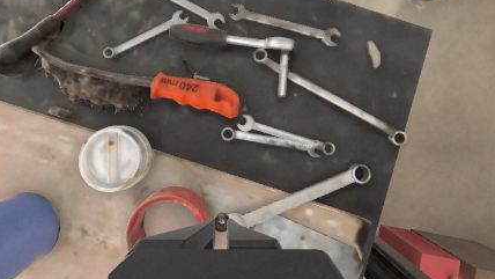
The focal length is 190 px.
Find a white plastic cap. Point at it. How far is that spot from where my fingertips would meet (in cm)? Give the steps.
Where the fingertips would meet: pixel (221, 227), depth ~ 13.8 cm
White plastic cap: pixel (119, 162), depth ~ 19.7 cm
Forward = object depth - fingertip depth = 19.7 - 13.8 = 5.9 cm
Right of the fingertips ~ -11.2 cm
Down from the fingertips ~ -3.2 cm
Distance = sqrt(forward**2 + right**2 + down**2) = sqrt(5.9**2 + (-11.2)**2 + (-3.2)**2) = 13.1 cm
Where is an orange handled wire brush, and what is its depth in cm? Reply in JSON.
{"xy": [90, 81], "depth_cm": 20.6}
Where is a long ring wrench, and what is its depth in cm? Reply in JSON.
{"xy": [344, 107], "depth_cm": 22.1}
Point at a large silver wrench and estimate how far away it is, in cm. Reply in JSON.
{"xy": [333, 182], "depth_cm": 21.1}
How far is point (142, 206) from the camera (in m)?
0.184
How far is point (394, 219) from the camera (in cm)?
100.9
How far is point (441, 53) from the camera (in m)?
1.052
